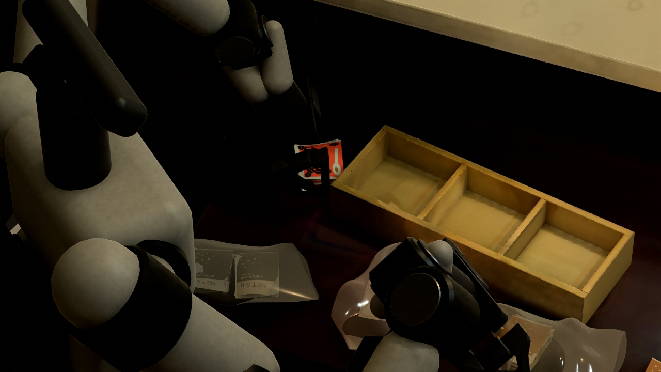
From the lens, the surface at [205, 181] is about 3.48m away.
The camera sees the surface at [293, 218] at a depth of 2.90m.
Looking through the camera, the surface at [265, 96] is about 2.82m away.
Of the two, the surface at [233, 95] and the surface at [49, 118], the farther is the surface at [233, 95].
